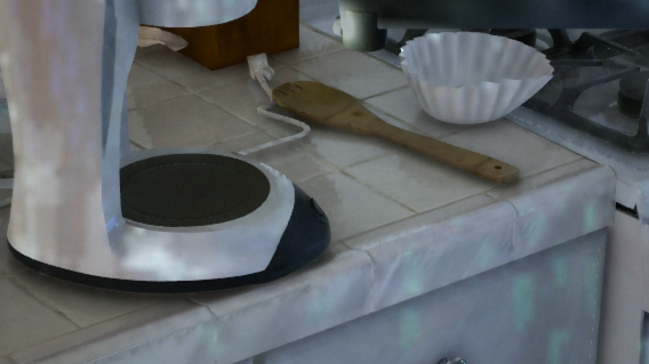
camera depth of the white power cord @ <255, 61> = 2.12 meters
the stove @ <567, 94> distance to camera = 2.05 meters
the crumpled off-white sheet @ <157, 35> camera distance = 2.16 meters
excess range of the wooden utensil @ <311, 100> relative to the white coffee machine @ <133, 236> = 0.36 meters
lens-to-spot at pixel <99, 265> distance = 1.70 meters
the spot at pixel <208, 178> distance from lens = 1.80 meters
